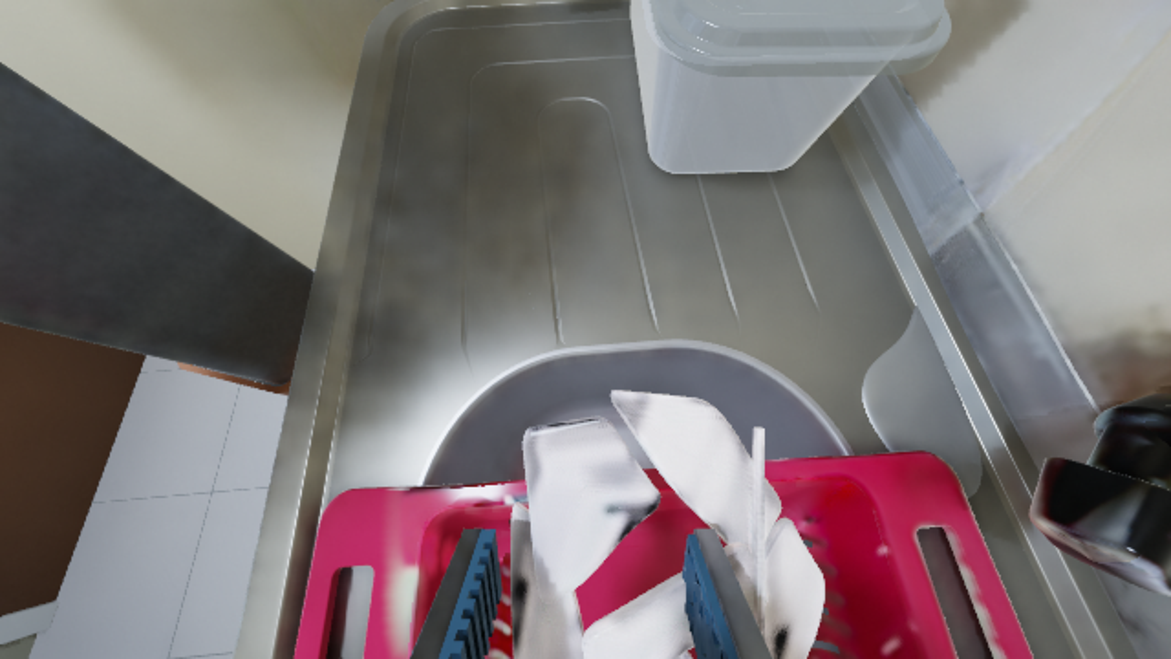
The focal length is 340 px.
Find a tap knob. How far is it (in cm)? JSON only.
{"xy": [1104, 531], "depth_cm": 14.4}
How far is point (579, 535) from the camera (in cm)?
10.5
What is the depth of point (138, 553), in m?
1.07
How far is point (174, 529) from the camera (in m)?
1.10
